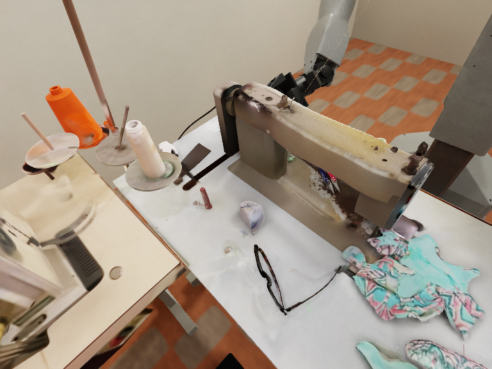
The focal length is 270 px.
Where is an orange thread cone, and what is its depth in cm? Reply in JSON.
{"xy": [75, 119], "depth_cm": 61.3}
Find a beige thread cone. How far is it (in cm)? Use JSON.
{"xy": [148, 149], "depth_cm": 47.3}
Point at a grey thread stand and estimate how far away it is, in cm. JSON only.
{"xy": [119, 145], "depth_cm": 57.9}
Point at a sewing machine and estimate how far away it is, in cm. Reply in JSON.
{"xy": [355, 214], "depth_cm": 64.4}
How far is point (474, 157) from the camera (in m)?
1.120
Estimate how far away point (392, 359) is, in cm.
44.9
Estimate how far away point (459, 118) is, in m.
0.817
